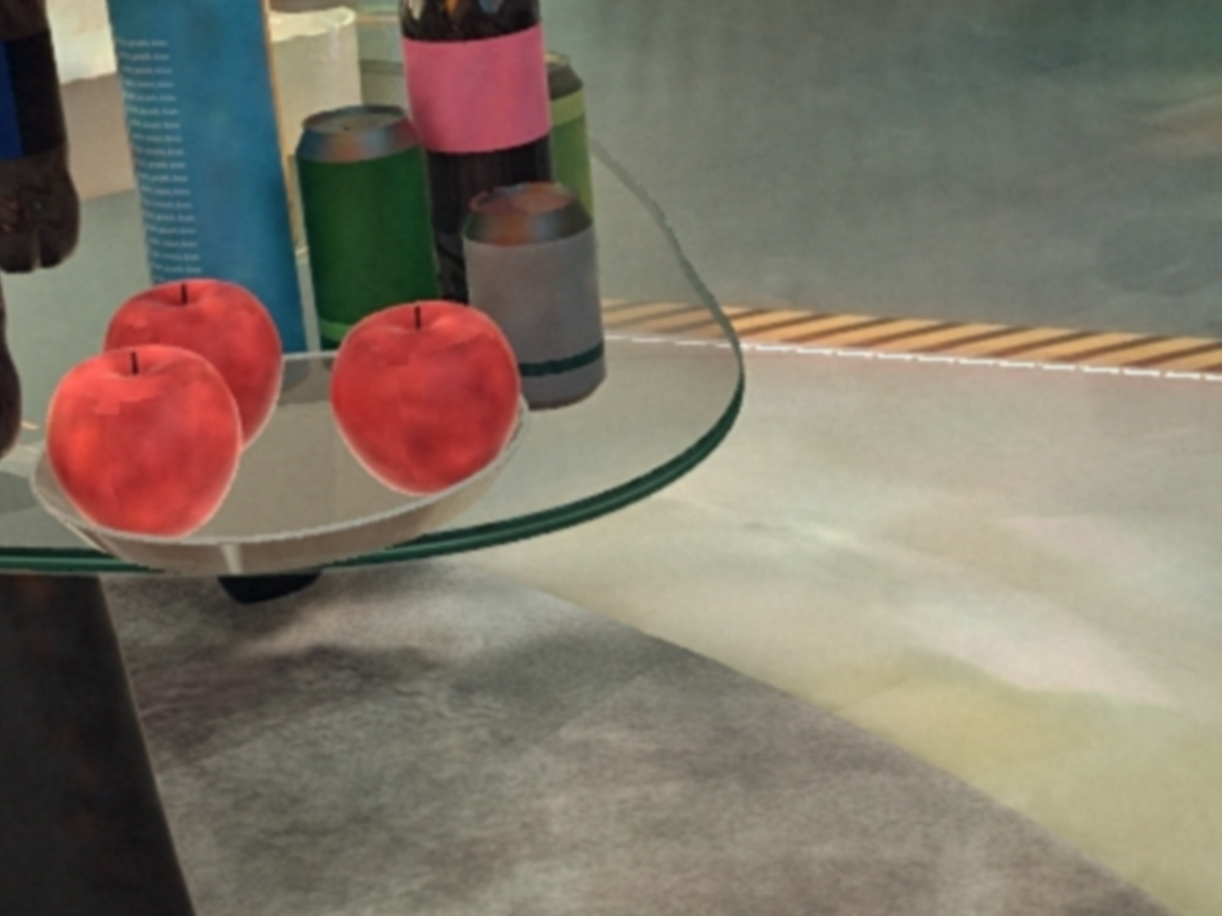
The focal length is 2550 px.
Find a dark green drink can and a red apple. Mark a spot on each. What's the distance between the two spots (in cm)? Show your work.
Dark green drink can: pixel (350, 215), depth ≈ 113.0 cm
Red apple: pixel (107, 448), depth ≈ 97.4 cm
Gap in the image plane ≈ 13.5 cm
Depth gap = 113.0 - 97.4 = 15.6 cm
Straight-line distance = √(gap in the image plane² + depth gap²) = √(13.5² + 15.6²) = 20.6 cm
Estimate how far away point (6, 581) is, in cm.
109.9
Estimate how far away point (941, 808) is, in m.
1.534
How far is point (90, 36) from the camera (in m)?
1.825
